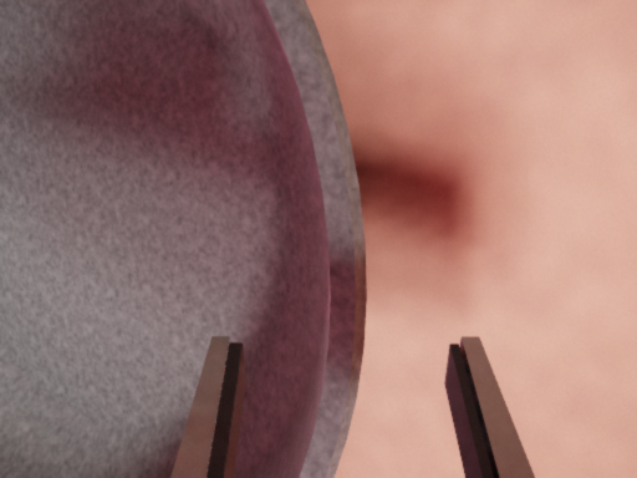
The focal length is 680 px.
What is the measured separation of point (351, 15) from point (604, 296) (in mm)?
117

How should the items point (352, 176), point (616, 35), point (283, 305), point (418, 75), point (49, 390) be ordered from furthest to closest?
point (49, 390) → point (283, 305) → point (418, 75) → point (616, 35) → point (352, 176)

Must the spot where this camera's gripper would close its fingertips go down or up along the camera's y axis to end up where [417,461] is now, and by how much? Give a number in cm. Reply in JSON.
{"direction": "down", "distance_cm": 5.0}

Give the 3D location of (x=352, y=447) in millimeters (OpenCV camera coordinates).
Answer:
(13, 77, 252)

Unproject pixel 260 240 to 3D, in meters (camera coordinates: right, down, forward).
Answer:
(-0.021, 0.001, 0.251)

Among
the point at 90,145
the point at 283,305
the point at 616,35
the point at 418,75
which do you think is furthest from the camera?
the point at 90,145

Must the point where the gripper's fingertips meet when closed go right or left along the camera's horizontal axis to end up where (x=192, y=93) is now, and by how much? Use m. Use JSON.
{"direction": "left", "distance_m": 0.053}

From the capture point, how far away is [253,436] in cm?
25.2

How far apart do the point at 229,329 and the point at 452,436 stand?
0.092 metres

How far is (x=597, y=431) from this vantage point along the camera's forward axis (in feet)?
0.679

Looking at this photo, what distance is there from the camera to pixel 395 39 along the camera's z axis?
216 mm

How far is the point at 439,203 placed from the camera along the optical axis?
0.717ft

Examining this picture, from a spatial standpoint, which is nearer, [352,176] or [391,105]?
[352,176]

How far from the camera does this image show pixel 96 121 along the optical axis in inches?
11.05

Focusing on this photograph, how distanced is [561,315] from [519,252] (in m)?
0.023

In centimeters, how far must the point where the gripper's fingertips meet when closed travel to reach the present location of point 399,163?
8.7

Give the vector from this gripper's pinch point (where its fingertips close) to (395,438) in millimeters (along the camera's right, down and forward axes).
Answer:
(21, 43, 85)

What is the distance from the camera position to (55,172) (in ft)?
0.978

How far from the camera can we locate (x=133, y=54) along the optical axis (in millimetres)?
265

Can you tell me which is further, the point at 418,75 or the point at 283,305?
the point at 283,305

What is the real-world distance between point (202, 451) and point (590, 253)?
12.9cm

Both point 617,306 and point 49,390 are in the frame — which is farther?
point 49,390

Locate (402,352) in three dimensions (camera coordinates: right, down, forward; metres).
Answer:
(0.029, 0.039, 0.235)

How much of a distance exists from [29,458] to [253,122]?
197mm

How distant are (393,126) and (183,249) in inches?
3.94

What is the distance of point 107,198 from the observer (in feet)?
0.937

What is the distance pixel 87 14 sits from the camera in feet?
0.894
